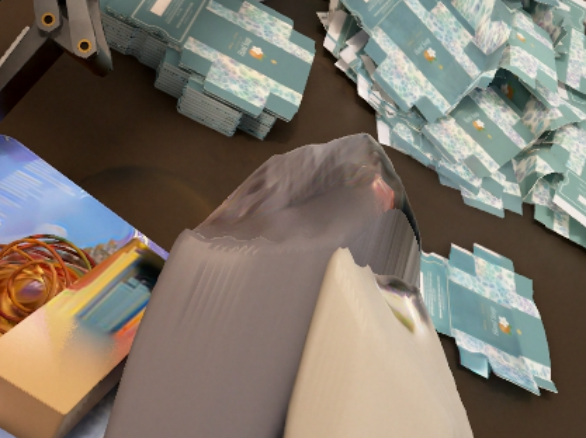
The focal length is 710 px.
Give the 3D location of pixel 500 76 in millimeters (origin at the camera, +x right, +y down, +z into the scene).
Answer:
(212, -145, 724)

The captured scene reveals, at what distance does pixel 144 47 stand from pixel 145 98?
0.044 metres

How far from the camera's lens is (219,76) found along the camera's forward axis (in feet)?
1.739

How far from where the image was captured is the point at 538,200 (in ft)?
2.200

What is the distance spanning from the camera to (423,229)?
0.575m

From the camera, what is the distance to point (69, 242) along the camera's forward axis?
32.4 centimetres

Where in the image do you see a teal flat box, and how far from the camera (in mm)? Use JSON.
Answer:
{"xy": [257, 49], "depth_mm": 576}

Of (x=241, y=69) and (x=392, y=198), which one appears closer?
(x=392, y=198)

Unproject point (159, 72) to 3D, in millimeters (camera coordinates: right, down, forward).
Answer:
(-101, -111, 534)

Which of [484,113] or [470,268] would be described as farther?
[484,113]

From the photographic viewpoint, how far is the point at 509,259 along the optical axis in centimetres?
60.3

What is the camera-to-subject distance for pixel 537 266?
0.615 meters

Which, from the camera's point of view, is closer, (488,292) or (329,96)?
(488,292)

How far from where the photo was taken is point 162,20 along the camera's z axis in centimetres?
54.3

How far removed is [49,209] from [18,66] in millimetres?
69

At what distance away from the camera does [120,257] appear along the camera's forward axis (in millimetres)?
299

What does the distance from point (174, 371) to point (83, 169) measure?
9.30 inches

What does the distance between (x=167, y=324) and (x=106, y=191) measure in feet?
0.706
